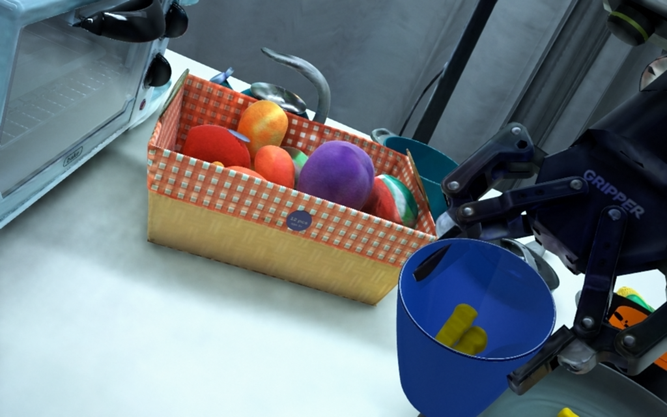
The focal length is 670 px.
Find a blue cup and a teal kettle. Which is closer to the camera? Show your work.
Blue cup: at (501, 299), depth ≈ 36.9 cm
Teal kettle: at (320, 116), depth ≈ 79.1 cm
Depths: 36.9 < 79.1
Closer to the camera: blue cup
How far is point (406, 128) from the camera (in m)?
1.50
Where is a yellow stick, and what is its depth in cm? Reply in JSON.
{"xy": [454, 323], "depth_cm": 37.0}
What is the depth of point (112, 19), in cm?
45.6
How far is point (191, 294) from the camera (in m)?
0.55
